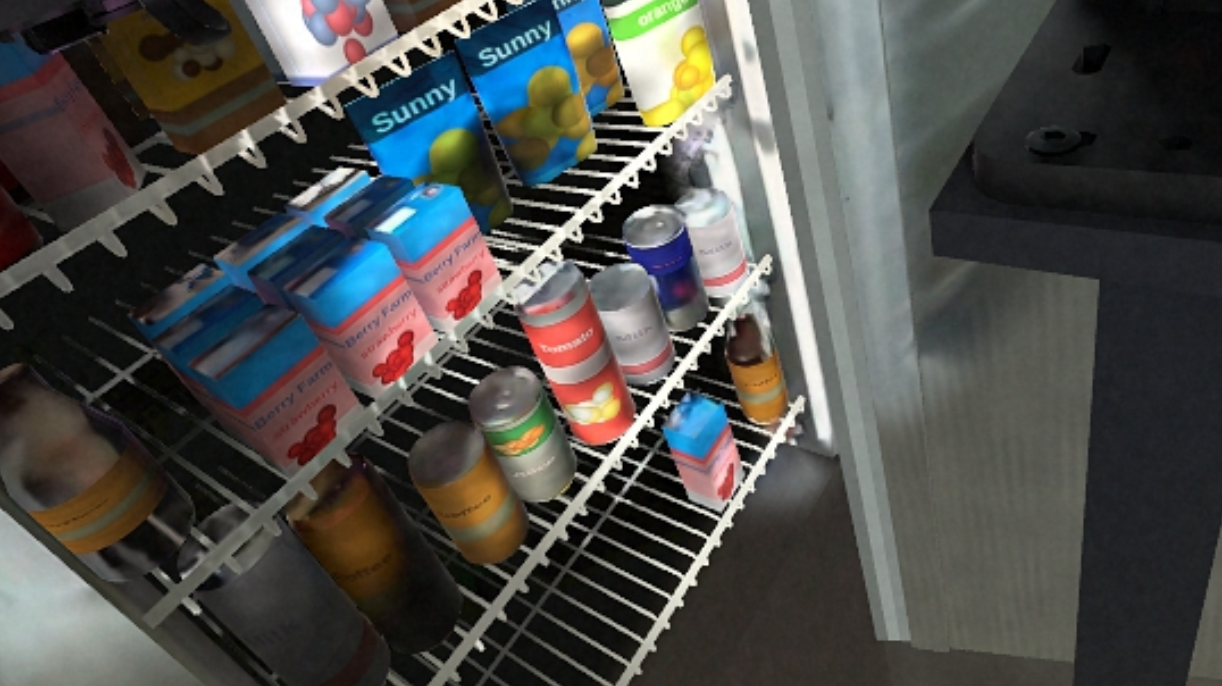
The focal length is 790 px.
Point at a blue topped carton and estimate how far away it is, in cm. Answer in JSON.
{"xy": [294, 371], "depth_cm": 37.1}
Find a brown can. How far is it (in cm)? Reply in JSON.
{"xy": [400, 596], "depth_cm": 45.9}
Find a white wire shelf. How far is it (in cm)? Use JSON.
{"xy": [482, 310], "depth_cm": 44.7}
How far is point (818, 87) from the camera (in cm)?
61.7
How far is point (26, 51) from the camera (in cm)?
28.8
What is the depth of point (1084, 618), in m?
0.349
